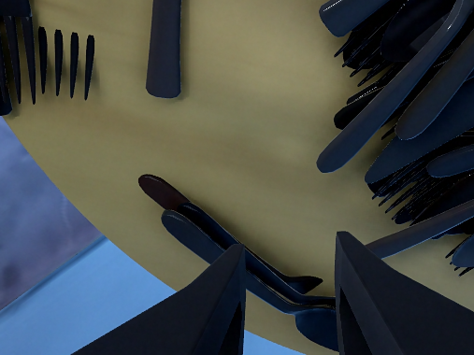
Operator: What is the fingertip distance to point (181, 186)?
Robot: Around 13.4 cm, I'd say.
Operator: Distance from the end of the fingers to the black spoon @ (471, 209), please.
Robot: Approximately 12.6 cm.
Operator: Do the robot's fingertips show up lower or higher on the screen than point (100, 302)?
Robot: In the picture, the robot's fingertips appear higher than point (100, 302).
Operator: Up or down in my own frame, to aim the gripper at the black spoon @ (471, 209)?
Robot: Shift down.
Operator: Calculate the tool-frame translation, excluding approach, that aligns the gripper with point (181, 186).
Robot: Move the gripper 4.9 cm left and 4.5 cm down.
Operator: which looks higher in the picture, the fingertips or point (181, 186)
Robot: Point (181, 186) is higher in the picture.
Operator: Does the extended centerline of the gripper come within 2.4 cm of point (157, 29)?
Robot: No
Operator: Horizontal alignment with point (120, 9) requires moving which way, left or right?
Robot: Looks like left.
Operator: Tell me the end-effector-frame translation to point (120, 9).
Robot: In gripper coordinates, the offset from the fingertips to point (120, 9) is 6.1 cm left, 3.8 cm up and 10.0 cm forward.
